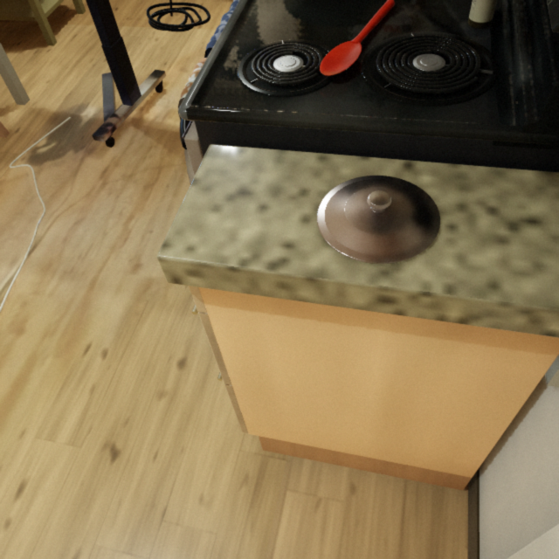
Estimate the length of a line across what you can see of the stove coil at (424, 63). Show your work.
Physical size ≈ 17.8 cm
Endpoints: (376, 59), (479, 68)
Size in pixels = √((479 - 376)² + (68 - 59)²) = 103 px
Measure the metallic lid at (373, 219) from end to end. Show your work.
Physical size ≈ 18.1 cm
Endpoints: (317, 219), (439, 219)
Size in pixels = 439 - 317 = 122 px
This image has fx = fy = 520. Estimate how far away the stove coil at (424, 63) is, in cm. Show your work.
Distance from the camera = focal length · physical size / size in pixels = 520 · 17.8 / 103 = 89.9 cm
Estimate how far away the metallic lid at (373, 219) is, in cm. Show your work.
Distance from the camera = focal length · physical size / size in pixels = 520 · 18.1 / 122 = 77.1 cm
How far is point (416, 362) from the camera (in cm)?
87.9
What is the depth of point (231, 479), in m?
1.395
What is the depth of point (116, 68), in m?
2.221
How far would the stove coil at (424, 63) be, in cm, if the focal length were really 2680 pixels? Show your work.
Distance from the camera = focal length · physical size / size in pixels = 2680 · 17.8 / 103 = 463.1 cm
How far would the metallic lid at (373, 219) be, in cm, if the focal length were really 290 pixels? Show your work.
Distance from the camera = focal length · physical size / size in pixels = 290 · 18.1 / 122 = 43.0 cm
